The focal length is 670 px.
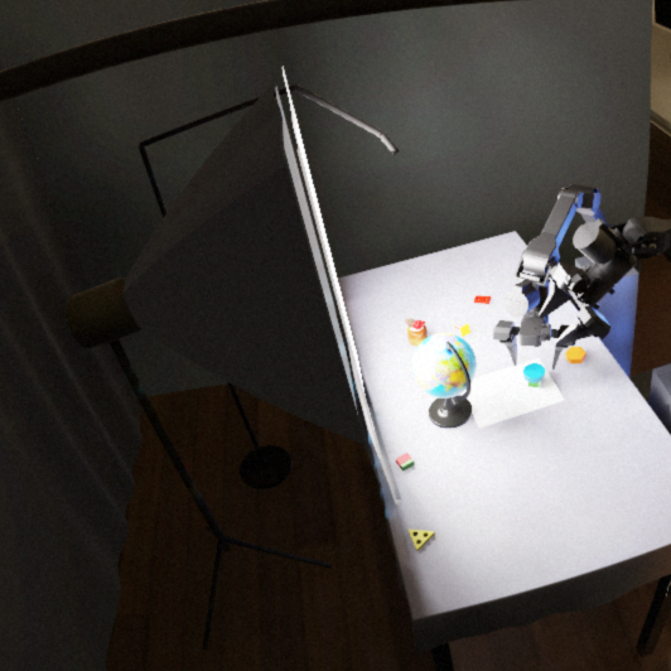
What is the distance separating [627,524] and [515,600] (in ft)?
0.852

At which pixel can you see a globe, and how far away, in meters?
(439, 366), 1.340 meters

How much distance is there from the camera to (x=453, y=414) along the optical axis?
147.0 centimetres

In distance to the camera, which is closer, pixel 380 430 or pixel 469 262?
pixel 380 430

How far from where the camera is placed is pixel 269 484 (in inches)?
94.06

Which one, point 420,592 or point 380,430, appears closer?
point 420,592

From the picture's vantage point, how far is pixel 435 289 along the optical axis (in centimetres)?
186.5

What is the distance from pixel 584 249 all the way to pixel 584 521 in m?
0.520

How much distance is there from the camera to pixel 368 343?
1.744m

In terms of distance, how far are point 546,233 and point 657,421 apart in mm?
481

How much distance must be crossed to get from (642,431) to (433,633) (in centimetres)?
60.4

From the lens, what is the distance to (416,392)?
5.145ft

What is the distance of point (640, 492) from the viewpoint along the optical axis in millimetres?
1207

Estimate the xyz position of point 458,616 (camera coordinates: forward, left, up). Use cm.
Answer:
(113.4, -21.7, -51.5)

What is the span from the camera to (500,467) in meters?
1.346

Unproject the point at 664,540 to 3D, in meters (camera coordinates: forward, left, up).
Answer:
(1.111, -0.604, -0.399)

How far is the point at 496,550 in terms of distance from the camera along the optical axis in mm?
1196

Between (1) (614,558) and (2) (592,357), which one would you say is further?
(2) (592,357)
